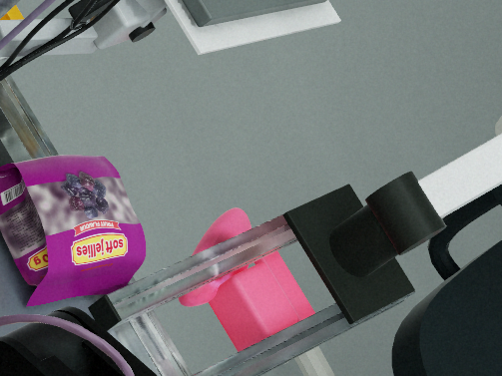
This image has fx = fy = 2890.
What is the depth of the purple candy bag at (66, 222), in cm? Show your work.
True span ≈ 15.3 cm
Edge pixels: (42, 157), (95, 295)
Apparent span = √((95 - 42)² + (295 - 157)²) = 148 px
Depth = focal length · true span / apparent span = 2890 · 15.3 / 148 = 298.8 cm
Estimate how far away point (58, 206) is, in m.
2.879
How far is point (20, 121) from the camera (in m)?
3.019
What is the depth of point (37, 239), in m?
2.891
